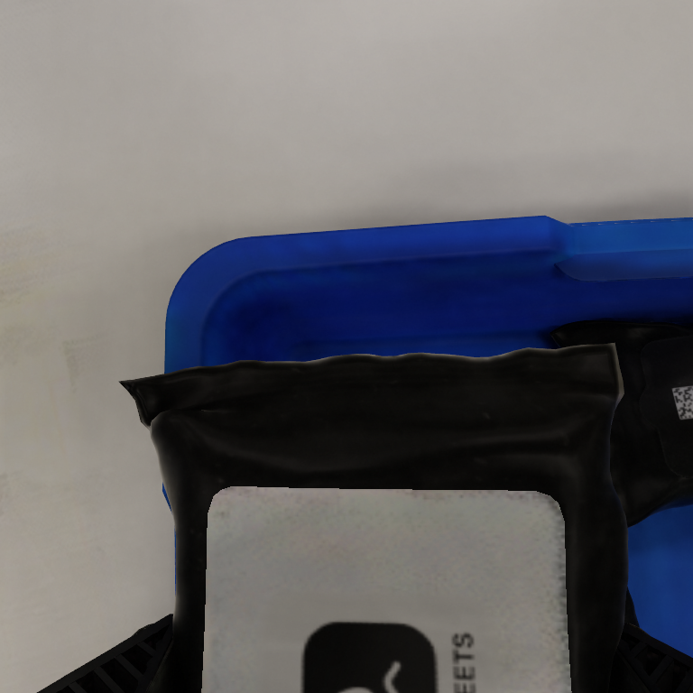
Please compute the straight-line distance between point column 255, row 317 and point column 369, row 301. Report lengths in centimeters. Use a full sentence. Measured in 3D, the distance from point column 255, row 317 to point column 369, row 301 is 4.0 cm.
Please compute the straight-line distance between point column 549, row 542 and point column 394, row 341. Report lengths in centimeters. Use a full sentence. A string stretched from point column 549, row 542 to point column 394, row 341 would measure 15.4 cm.
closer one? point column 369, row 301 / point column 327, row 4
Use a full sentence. Point column 369, row 301 and point column 327, row 4 differ in depth, and the closer of them is point column 369, row 301.
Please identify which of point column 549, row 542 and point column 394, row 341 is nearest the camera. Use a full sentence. Between point column 549, row 542 and point column 394, row 341, the one that comes first in depth is point column 549, row 542.
